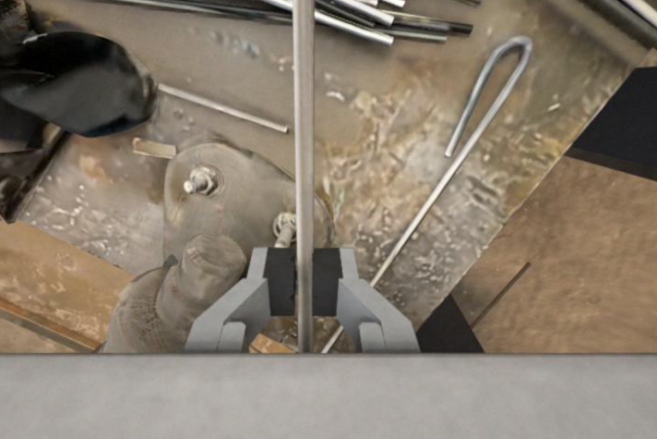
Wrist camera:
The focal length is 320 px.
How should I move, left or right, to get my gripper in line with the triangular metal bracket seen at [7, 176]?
left
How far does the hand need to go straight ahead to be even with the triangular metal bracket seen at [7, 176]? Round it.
~13cm
